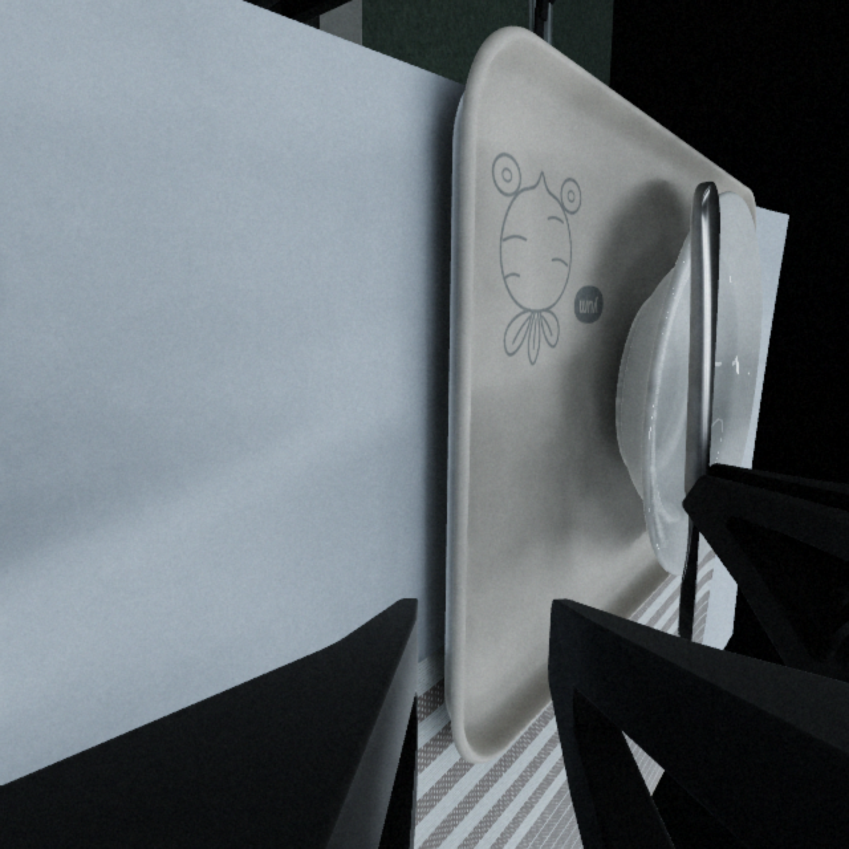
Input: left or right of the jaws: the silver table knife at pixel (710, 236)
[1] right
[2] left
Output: 1
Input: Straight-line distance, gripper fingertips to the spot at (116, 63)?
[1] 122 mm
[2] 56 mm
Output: 1
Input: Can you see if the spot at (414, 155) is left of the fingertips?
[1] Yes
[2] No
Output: 1
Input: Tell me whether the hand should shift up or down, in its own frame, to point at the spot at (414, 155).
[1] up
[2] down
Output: 1
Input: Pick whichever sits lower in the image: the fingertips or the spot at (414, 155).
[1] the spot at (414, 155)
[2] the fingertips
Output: 2
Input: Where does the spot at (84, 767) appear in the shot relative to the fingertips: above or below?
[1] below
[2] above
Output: 1
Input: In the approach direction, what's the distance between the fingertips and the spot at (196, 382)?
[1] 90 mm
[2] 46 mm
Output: 2
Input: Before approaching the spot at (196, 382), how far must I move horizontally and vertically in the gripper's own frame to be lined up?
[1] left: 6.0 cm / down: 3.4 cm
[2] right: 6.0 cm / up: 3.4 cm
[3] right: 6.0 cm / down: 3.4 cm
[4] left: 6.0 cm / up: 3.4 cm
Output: 4
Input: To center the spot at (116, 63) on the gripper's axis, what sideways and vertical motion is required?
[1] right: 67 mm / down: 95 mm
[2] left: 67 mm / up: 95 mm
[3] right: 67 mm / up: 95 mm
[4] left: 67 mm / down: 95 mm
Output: 2
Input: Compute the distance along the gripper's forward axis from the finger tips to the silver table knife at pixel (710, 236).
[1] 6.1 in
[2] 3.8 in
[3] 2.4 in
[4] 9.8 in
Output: 2
